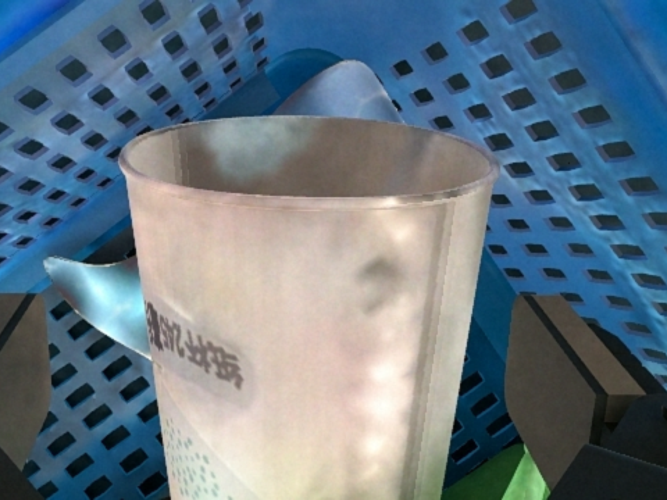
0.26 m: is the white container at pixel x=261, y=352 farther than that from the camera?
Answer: No.
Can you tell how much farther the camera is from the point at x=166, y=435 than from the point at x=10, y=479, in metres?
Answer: 0.092 m.
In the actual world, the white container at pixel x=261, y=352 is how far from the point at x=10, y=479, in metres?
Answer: 0.070 m.
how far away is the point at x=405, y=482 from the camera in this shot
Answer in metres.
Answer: 0.166 m.
